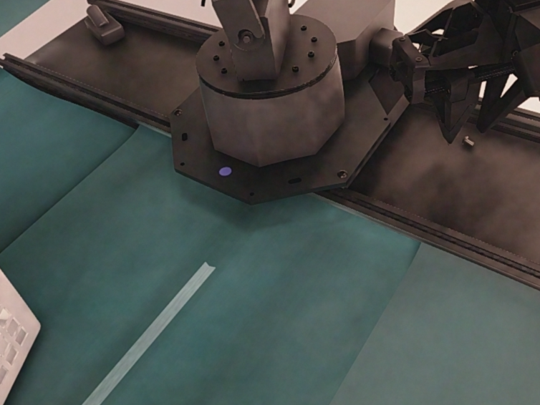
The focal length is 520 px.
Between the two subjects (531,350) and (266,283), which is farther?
(266,283)

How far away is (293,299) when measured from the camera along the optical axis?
0.416m

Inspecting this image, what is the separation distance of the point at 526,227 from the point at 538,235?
1.1 centimetres

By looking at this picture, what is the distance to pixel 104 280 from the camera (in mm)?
454

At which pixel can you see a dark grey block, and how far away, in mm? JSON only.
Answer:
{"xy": [109, 26], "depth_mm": 716}

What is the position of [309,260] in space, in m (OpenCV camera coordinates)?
(0.034, 0.049, 0.438)

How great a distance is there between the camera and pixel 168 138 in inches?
22.03

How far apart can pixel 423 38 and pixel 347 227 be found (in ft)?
0.544

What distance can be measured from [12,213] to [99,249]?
4.77 inches

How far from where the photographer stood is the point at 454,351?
371 mm

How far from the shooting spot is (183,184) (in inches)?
20.38

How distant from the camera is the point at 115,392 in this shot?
1.264ft

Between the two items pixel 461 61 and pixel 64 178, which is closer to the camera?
pixel 461 61

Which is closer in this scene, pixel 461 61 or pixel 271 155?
pixel 461 61

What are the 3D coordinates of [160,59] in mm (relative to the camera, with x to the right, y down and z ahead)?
(-144, -188, 682)

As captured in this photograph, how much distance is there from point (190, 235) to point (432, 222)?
0.213m

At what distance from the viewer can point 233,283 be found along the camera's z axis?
1.422 ft

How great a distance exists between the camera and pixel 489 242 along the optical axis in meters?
0.433
